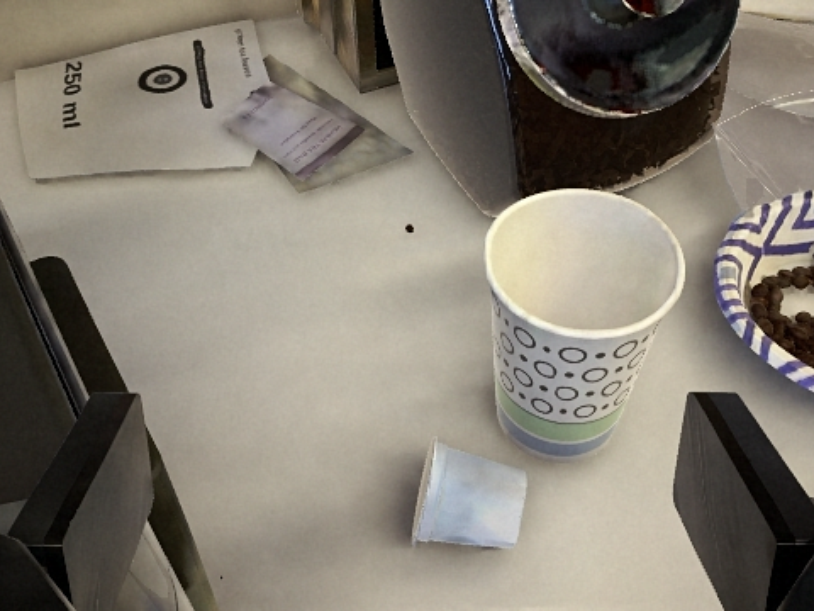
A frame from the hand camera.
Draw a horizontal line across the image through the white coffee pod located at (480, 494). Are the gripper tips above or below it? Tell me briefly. In the image, the gripper tips are above the white coffee pod located at (480, 494).
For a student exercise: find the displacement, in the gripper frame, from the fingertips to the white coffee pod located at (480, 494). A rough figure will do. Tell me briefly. Roughly 3 cm right, 16 cm down and 19 cm forward.
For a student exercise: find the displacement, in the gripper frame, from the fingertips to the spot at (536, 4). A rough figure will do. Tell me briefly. Roughly 6 cm right, 3 cm up and 32 cm forward.
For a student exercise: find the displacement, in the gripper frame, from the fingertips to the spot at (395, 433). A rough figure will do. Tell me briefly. Roughly 0 cm left, 17 cm down and 26 cm forward.
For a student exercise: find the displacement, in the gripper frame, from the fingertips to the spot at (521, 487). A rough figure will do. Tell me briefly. Roughly 5 cm right, 16 cm down and 19 cm forward.
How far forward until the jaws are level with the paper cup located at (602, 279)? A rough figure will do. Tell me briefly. Around 27 cm to go.
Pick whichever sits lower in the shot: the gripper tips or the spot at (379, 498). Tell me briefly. In the shot, the spot at (379, 498) appears lower than the gripper tips.
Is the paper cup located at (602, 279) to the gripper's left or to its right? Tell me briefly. Going by the photo, right.
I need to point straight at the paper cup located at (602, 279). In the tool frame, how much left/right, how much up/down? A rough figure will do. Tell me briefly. Go 10 cm right and 9 cm down.
